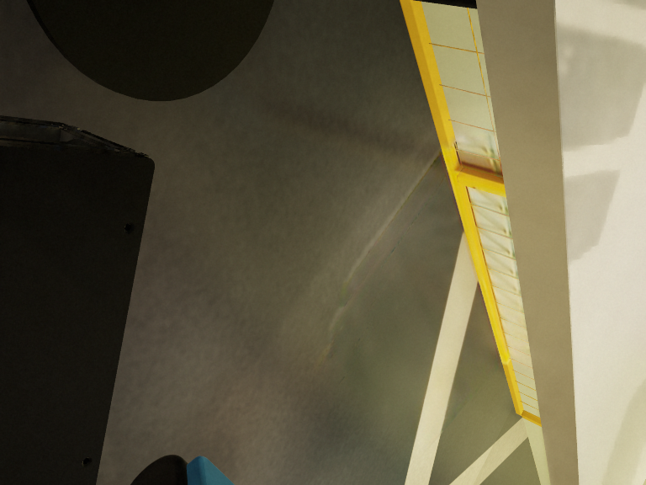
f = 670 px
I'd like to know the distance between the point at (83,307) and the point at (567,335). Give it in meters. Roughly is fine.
0.42 meters
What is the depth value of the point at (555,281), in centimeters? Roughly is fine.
21 centimeters
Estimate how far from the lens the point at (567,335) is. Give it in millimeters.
238 millimeters
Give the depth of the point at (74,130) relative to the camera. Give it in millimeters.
602 millimeters
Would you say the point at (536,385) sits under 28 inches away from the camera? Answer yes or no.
Yes
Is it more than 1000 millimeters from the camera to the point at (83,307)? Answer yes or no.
No
